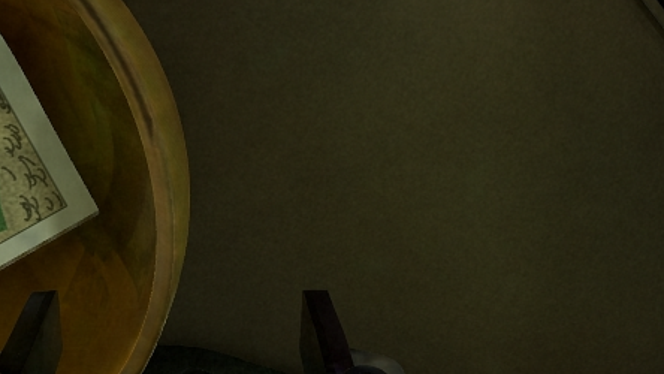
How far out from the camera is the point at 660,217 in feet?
1.463

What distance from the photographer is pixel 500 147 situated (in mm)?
404

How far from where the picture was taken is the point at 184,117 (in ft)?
1.188

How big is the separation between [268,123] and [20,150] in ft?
0.472

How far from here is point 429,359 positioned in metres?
0.457

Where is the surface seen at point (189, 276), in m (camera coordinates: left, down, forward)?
(0.096, 0.059, 0.399)

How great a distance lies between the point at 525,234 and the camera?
43.1cm

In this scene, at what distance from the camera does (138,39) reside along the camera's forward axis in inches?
8.95

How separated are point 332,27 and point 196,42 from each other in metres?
0.078

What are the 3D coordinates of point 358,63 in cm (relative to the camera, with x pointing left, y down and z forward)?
(-1.2, -7.1, 36.7)

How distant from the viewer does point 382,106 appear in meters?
0.380

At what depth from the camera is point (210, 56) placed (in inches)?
13.92

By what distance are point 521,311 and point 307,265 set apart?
149 millimetres

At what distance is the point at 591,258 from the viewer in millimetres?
446

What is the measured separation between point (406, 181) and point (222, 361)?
17.1 cm

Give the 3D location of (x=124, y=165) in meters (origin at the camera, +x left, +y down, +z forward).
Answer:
(0.119, -0.012, 0.337)
